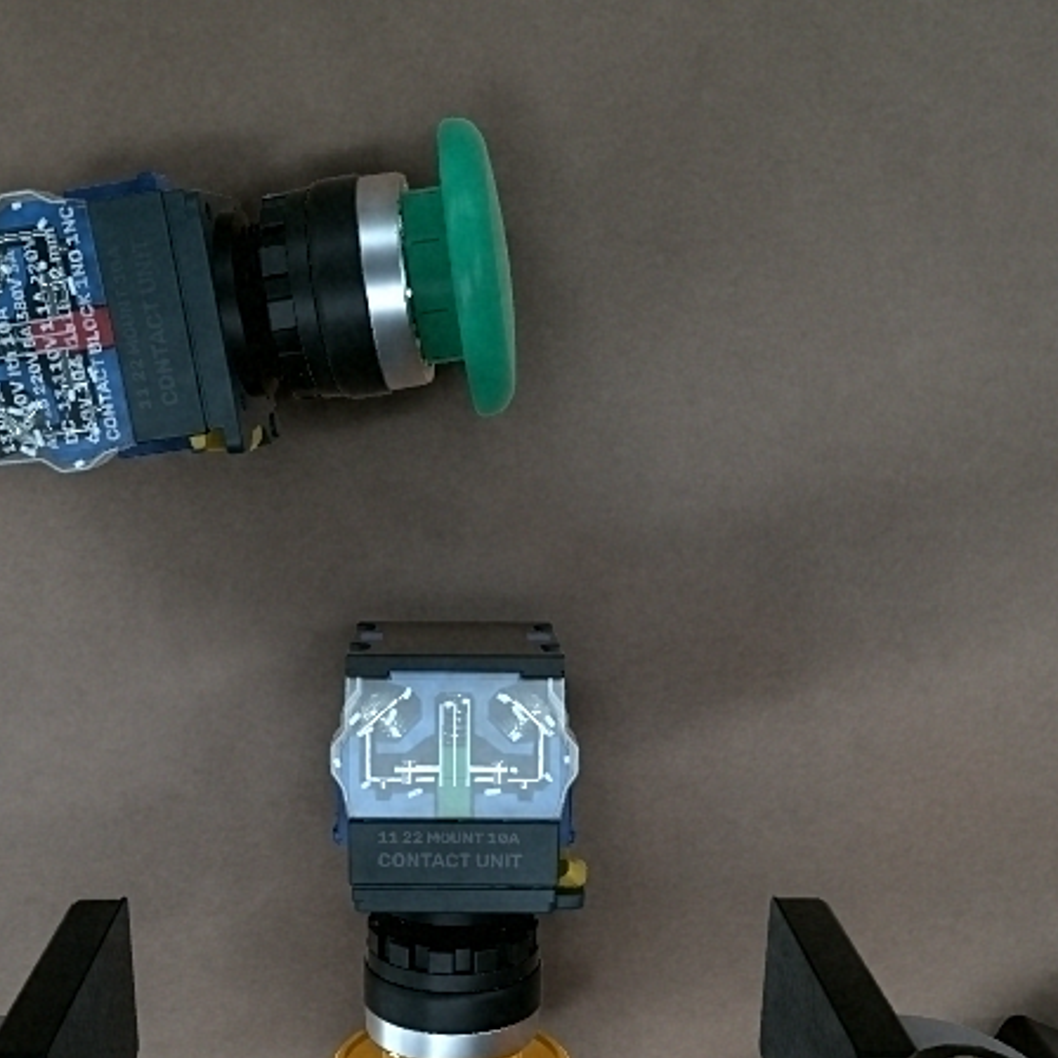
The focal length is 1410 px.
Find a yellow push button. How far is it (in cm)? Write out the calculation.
Pixel: (485, 738)
Edge pixels: (349, 882), (585, 880)
Span in the image = sqrt((585 - 349)^2 + (882 - 880)^2) = 236 px
True span: about 3.6 cm
Distance = focal length * true span / span in the image = 1410 * 3.6 / 236 = 21.5 cm
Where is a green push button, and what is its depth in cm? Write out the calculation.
Pixel: (67, 362)
Edge pixels: (196, 189), (240, 453)
Span in the image = sqrt((240 - 196)^2 + (453 - 189)^2) = 268 px
True span: about 3.4 cm
Distance = focal length * true span / span in the image = 1410 * 3.4 / 268 = 17.9 cm
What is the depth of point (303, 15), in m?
0.207
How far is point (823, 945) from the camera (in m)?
0.151
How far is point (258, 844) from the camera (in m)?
0.248
